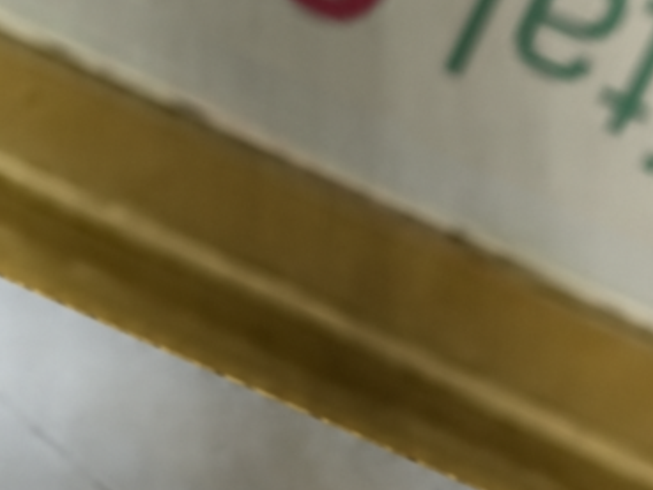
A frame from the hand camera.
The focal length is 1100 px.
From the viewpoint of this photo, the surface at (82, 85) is 2.4 in away.
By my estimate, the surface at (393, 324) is 2.4 in from the camera.
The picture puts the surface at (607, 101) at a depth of 2.4 in.
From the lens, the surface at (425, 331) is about 2.4 in away.
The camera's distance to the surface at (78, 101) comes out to 2.4 in.
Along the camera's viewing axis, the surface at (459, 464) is 2.4 in out.
